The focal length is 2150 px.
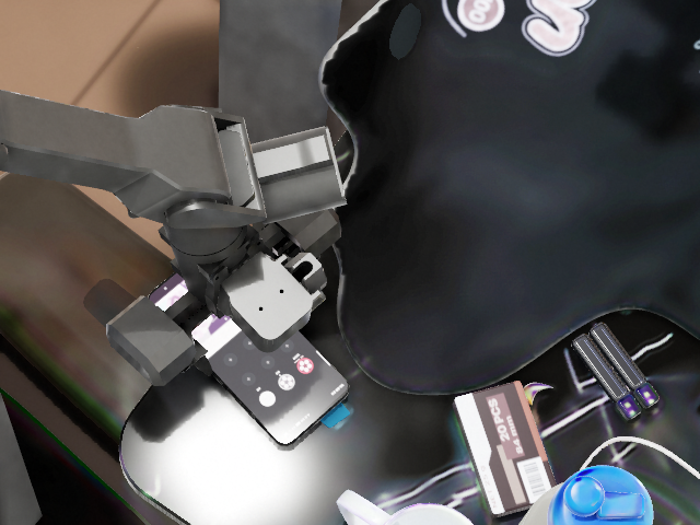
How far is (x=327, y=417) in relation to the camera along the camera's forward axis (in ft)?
5.405

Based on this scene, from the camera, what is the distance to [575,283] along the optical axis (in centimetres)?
168.2

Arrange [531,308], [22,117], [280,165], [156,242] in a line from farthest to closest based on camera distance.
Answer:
[156,242] → [531,308] → [280,165] → [22,117]

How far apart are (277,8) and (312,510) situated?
590mm

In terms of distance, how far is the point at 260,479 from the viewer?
1.631 metres

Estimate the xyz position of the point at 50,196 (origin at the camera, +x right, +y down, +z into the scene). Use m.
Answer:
(-0.315, -0.070, 2.266)

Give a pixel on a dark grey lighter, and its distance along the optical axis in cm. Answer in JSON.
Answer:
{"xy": [617, 351], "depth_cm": 167.0}

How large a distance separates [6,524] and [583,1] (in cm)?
81.6

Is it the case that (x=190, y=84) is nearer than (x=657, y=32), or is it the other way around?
(x=657, y=32)

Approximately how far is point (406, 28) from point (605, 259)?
255 mm

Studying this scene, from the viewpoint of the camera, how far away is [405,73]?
174.4cm

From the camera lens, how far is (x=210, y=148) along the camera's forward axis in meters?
1.429

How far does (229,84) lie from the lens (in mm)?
2283

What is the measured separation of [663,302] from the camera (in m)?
1.690

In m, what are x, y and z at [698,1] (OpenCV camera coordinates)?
(0.277, -0.208, 1.713)

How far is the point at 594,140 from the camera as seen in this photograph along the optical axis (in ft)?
5.511

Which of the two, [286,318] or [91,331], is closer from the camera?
[286,318]

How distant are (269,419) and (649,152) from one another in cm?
36.1

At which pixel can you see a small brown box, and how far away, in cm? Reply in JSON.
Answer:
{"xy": [509, 456], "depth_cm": 163.1}
